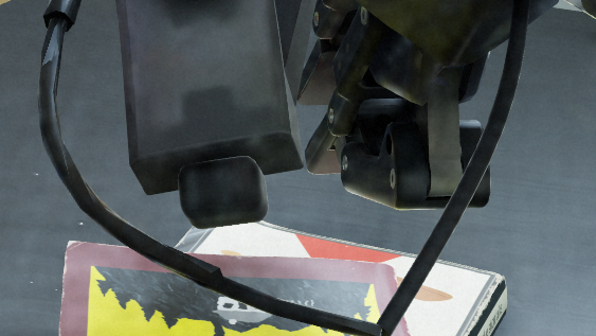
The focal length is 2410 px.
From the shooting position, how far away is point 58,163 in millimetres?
581

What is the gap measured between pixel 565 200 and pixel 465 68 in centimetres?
25.6

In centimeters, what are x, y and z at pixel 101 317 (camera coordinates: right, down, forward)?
(-5.8, 4.4, 71.0)

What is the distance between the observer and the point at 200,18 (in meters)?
0.557

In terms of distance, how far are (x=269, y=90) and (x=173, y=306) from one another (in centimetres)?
18.6

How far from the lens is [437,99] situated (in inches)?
25.62

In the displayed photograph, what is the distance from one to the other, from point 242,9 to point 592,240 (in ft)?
1.103

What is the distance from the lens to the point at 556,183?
0.909 meters

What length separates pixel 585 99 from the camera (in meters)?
0.990

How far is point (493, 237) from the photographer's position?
33.89 inches

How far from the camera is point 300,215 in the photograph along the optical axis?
866 millimetres

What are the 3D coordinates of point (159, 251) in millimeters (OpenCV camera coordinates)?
(-31, 19, 544)

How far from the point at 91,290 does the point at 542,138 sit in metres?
0.278

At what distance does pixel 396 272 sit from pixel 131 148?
0.847 feet

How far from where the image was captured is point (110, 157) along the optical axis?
901 millimetres

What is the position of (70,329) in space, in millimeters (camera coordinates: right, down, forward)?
(-66, 47, 701)

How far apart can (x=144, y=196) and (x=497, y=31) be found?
27.0 centimetres

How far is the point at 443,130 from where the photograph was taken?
65.2 centimetres
